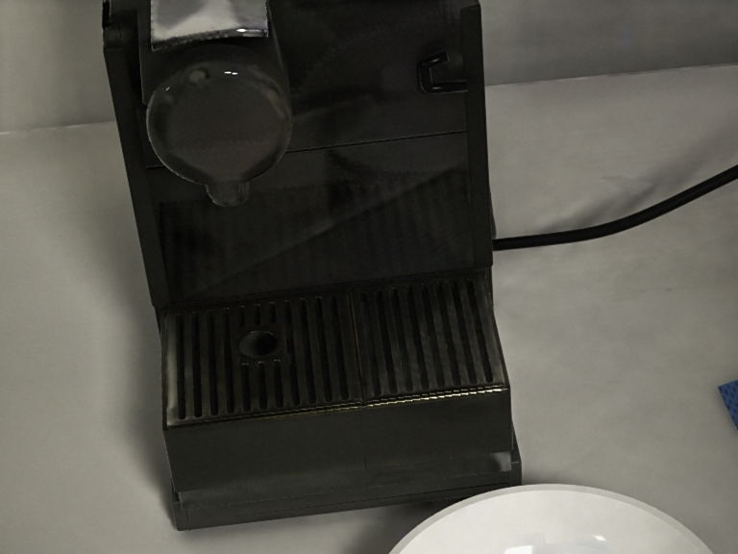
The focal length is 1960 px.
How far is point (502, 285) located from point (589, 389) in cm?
9.7

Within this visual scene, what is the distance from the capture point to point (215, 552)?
947 mm

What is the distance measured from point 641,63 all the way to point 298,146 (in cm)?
38.1

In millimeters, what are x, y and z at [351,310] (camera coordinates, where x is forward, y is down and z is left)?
(973, 16, 9)

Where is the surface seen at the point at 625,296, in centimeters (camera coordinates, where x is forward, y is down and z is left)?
(107.0, 1.1, -14.0)

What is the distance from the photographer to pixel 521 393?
1.017 meters

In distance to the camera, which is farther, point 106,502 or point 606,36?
point 606,36

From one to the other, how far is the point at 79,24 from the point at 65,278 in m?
0.170

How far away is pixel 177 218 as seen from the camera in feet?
3.080

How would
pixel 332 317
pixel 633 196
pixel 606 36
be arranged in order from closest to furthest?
pixel 332 317 → pixel 633 196 → pixel 606 36

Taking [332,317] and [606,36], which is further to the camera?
[606,36]

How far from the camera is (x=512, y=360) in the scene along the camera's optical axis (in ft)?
3.404

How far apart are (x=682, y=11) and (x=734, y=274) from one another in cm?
20.9

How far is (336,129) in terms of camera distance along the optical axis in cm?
91.5

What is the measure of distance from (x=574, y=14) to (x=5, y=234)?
0.370 metres

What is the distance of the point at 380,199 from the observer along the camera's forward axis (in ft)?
3.093

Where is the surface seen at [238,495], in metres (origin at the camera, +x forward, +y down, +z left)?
(0.936, 0.104, 0.062)

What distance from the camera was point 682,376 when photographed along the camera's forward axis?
3.338 feet

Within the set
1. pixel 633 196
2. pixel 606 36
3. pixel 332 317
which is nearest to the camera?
pixel 332 317

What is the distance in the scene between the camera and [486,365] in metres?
0.934

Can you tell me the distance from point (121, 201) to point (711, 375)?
37.4 centimetres

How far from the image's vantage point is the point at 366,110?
910 mm

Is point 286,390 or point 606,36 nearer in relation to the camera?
point 286,390
